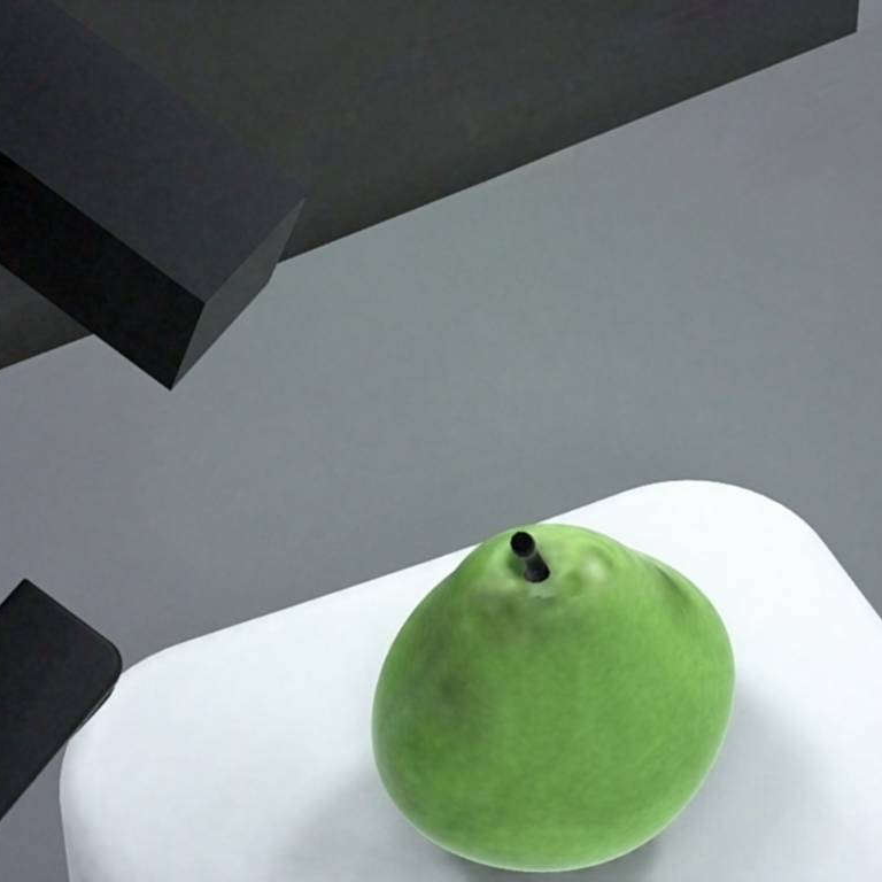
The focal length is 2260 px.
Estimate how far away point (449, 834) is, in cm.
43.8
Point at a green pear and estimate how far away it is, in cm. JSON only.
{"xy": [521, 645], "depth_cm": 40.8}
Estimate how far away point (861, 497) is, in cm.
67.2
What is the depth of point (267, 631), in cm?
51.5
